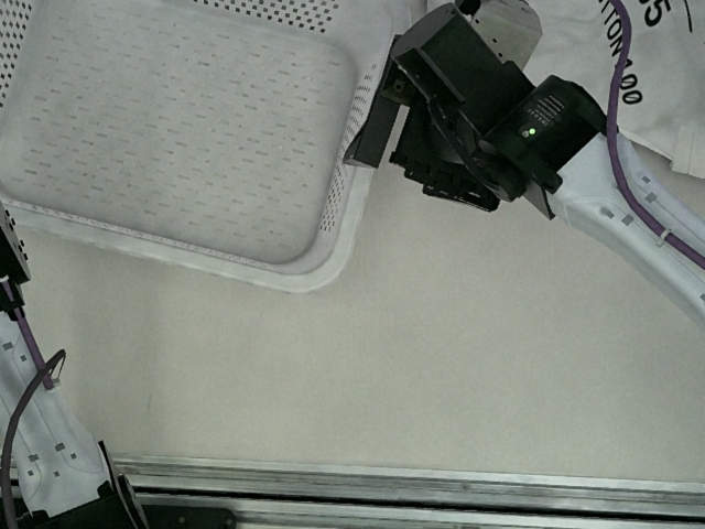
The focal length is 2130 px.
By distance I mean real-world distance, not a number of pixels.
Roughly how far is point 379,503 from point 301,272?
0.228 metres

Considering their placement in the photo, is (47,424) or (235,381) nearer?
(47,424)

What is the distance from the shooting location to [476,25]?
1561 mm

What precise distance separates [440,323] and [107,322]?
275 mm

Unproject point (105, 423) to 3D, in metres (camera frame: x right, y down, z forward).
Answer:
(-0.203, 0.130, 1.743)

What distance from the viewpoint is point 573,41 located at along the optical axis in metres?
1.756

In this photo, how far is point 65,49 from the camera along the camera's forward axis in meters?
1.802

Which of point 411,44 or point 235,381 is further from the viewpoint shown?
point 235,381

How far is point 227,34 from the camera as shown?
5.911 ft

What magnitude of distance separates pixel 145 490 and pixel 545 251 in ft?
1.271

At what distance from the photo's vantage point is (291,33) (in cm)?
179.9

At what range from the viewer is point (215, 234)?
69.69 inches

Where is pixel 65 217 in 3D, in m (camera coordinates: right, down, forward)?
(-0.227, -0.037, 1.683)

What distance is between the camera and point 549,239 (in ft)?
5.792

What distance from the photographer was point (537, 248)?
5.788 ft

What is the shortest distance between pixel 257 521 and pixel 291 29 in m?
0.414

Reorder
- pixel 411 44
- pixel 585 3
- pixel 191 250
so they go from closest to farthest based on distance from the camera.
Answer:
1. pixel 411 44
2. pixel 191 250
3. pixel 585 3
